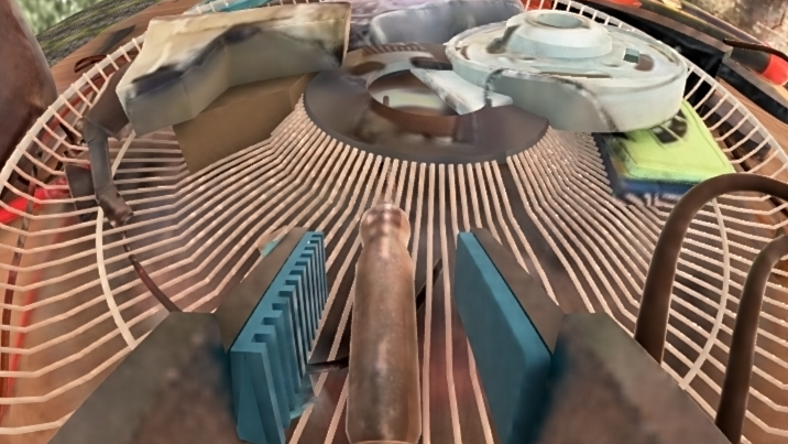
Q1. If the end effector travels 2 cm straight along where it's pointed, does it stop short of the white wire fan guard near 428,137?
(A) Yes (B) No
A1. (A) Yes

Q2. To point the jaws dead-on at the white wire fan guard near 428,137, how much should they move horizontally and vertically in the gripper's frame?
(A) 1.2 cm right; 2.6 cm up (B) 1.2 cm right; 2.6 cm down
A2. (A) 1.2 cm right; 2.6 cm up

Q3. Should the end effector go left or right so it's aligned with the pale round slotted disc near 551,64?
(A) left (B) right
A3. (B) right

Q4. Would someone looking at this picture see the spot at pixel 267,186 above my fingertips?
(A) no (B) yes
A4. (B) yes

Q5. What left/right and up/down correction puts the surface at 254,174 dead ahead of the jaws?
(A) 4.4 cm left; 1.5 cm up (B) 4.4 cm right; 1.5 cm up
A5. (A) 4.4 cm left; 1.5 cm up

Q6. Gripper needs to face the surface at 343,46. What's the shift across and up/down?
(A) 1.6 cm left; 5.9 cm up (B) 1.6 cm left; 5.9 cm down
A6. (A) 1.6 cm left; 5.9 cm up

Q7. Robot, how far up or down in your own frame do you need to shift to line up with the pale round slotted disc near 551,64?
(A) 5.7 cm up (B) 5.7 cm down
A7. (A) 5.7 cm up

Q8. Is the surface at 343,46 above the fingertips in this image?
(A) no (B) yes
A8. (B) yes

